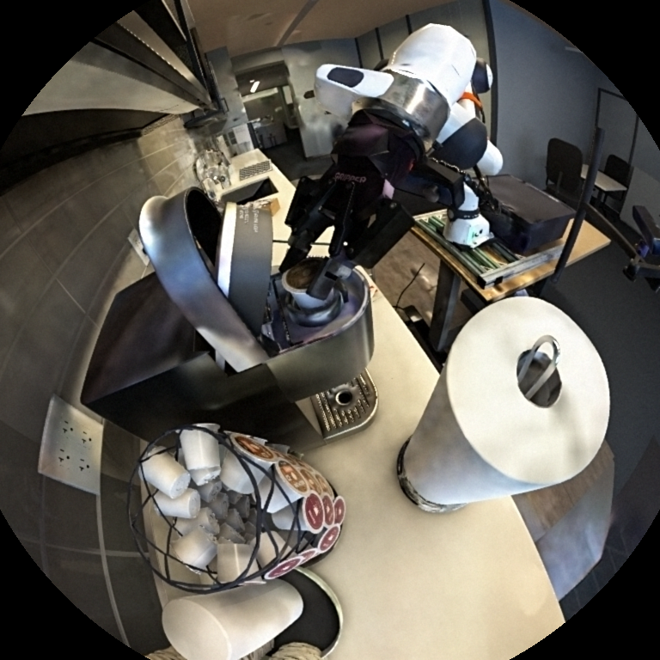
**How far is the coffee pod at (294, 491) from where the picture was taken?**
~202 mm

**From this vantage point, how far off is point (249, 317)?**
~191 mm

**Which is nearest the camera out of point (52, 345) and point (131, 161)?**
point (52, 345)

